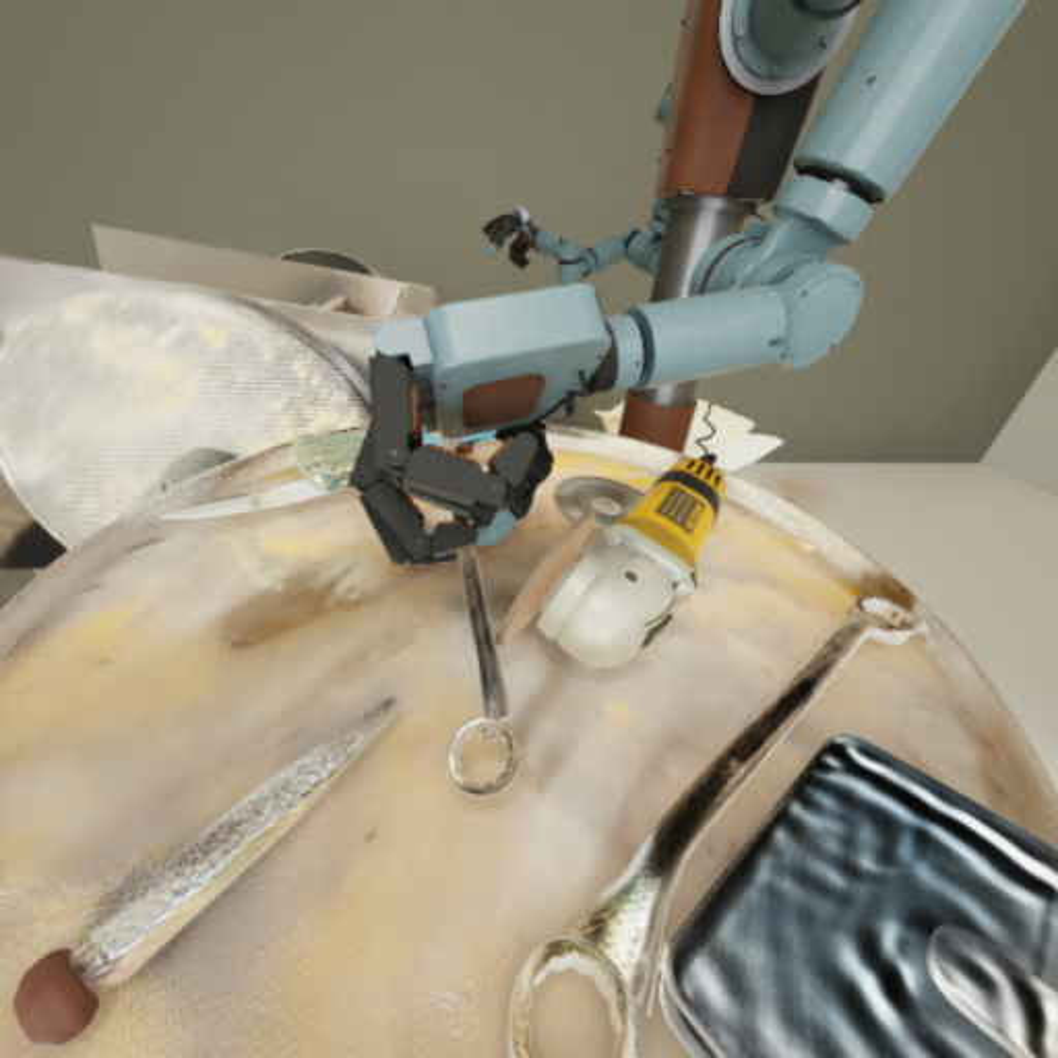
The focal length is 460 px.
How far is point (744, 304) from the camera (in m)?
0.27
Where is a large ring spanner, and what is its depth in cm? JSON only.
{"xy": [623, 949], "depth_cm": 16.2}
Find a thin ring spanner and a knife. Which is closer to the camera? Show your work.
Thin ring spanner: at (480, 616), depth: about 25.9 cm
Knife: at (215, 507), depth: about 36.7 cm
Compare the depths: 25.9 < 36.7
Closer to the camera: thin ring spanner
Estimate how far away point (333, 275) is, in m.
1.11
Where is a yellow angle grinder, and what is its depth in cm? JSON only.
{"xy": [654, 589], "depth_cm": 26.4}
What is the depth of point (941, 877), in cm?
17.7
